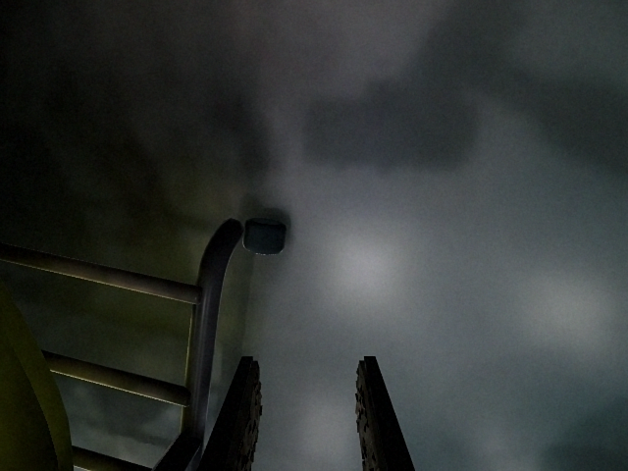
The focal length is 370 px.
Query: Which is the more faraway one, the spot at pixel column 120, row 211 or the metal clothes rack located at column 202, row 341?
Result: I'd go with the spot at pixel column 120, row 211.
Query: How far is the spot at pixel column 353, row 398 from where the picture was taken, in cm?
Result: The camera is 43.9 cm from the spot at pixel column 353, row 398.
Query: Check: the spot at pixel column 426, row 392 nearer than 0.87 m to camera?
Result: Yep
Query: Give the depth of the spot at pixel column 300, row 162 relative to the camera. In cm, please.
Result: Roughly 39.6 cm.
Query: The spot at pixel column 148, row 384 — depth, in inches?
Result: It's about 13.2 in away.
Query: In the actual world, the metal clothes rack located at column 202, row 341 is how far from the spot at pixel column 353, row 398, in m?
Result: 0.210 m
